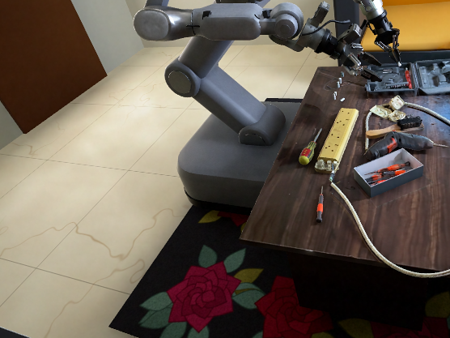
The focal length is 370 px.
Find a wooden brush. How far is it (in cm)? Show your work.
Pixel: (401, 126)
Edges: (365, 131), (422, 123)
Apparent span = √((422 − 365)² + (131 − 123)²) = 58 px
True span ≈ 16.9 cm
Depth = focal length × true span ÷ apparent span = 370 × 16.9 ÷ 58 = 107.8 cm
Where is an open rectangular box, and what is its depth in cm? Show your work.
Pixel: (405, 178)
Edges: (359, 184), (417, 160)
Apparent span = √((417 − 359)² + (184 − 160)²) = 63 px
True span ≈ 16.5 cm
Depth = focal length × true span ÷ apparent span = 370 × 16.5 ÷ 63 = 96.9 cm
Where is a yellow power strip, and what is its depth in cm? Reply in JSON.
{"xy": [319, 165], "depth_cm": 105.9}
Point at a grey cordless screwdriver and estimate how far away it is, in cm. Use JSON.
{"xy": [413, 141], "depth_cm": 103.5}
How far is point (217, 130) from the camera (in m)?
1.68
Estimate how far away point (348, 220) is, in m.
0.90
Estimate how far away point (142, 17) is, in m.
0.97
